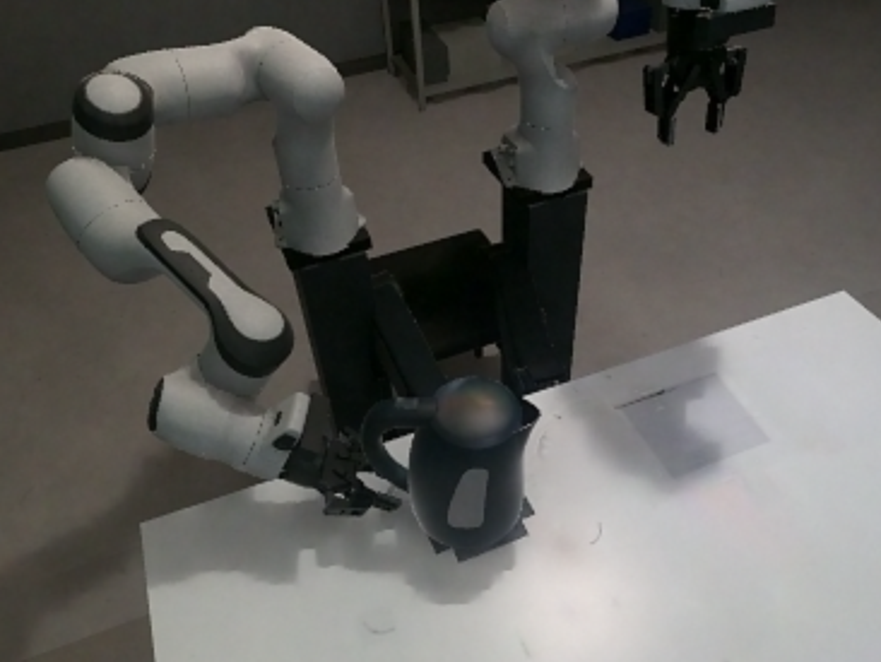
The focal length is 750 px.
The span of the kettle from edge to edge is 211 mm.
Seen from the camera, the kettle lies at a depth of 878 mm.
